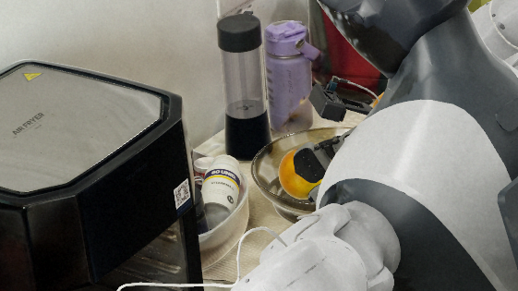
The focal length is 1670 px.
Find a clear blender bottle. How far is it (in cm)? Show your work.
Position in the image: (246, 137)
Edge pixels: (224, 104), (265, 102)
Span in the image = sqrt((265 - 224)^2 + (104 - 102)^2) = 41 px
Real span: about 6.9 cm
Depth = focal length * real span / span in the image = 1670 * 6.9 / 41 = 281.0 cm
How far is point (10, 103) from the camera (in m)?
2.20
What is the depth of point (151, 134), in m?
2.10
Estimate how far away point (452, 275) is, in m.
1.89
